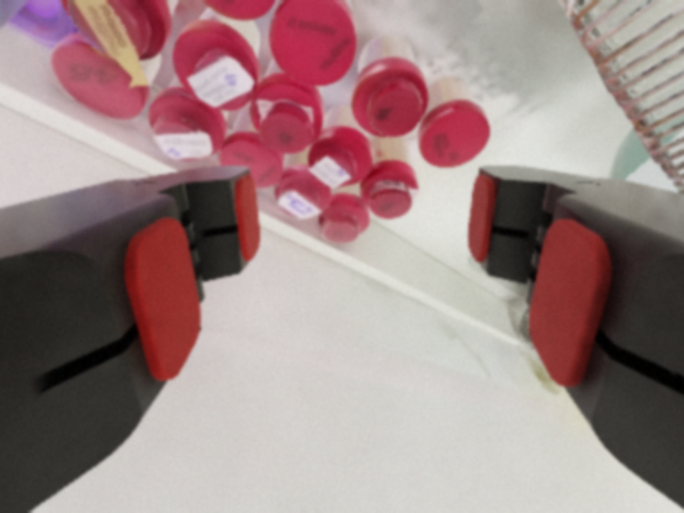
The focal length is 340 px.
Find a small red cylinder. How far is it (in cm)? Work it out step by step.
Pixel: (394, 202)
Edges: (368, 199), (411, 199)
Size in pixels = 411 - 368 = 43 px
Physical size ≈ 3.7 cm
Depth = focal length · physical size / size in pixels = 340 · 3.7 / 43 = 29.3 cm
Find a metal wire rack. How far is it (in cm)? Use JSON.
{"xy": [617, 73], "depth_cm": 13.5}
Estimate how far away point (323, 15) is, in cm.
19.6
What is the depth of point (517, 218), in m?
0.122
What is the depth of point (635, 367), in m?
0.058
